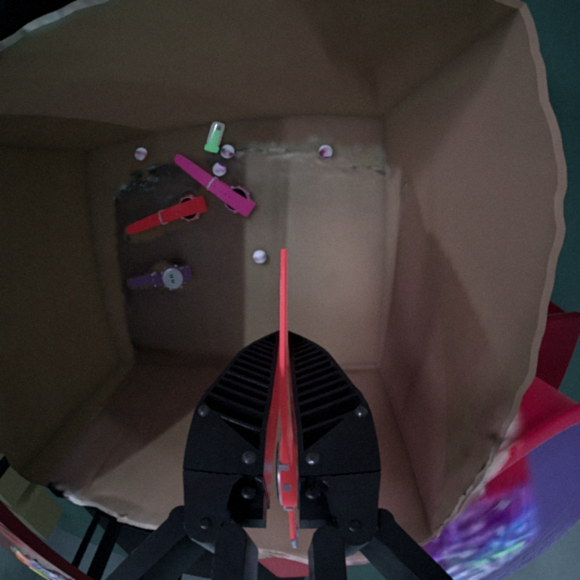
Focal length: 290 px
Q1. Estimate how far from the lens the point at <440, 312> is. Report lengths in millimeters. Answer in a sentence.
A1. The distance from the camera to the point at <440, 312> is 265 millimeters.

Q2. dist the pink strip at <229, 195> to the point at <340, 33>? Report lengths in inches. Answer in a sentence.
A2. The vector from the pink strip at <229, 195> to the point at <340, 33> has a length of 10.2 inches.

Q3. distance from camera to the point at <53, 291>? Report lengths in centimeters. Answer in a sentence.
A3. Seen from the camera, the point at <53, 291> lies at a depth of 31.8 centimeters.

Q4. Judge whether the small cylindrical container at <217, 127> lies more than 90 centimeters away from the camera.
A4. no

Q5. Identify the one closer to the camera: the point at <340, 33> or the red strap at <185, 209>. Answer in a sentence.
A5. From the camera's viewpoint, the closer of the point at <340, 33> and the red strap at <185, 209> is the point at <340, 33>.

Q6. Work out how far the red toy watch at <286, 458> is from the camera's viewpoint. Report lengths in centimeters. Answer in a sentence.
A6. From the viewpoint of this photo, the red toy watch at <286, 458> is 10.4 centimeters away.

